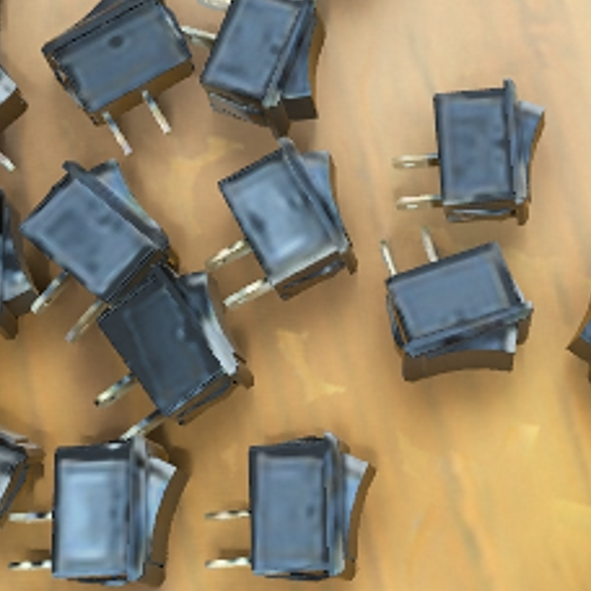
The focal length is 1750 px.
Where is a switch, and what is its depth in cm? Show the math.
Location: (169, 317)
Edge pixels: (135, 290), (187, 424)
Apparent size = √((187 − 135)² + (424 − 290)²) = 144 px
Actual size ≈ 2.3 cm
Depth = focal length × actual size / apparent size = 1750 × 2.3 / 144 = 28.0 cm
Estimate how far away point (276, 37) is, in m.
0.279
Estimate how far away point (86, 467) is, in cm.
25.5
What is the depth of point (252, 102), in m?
0.278
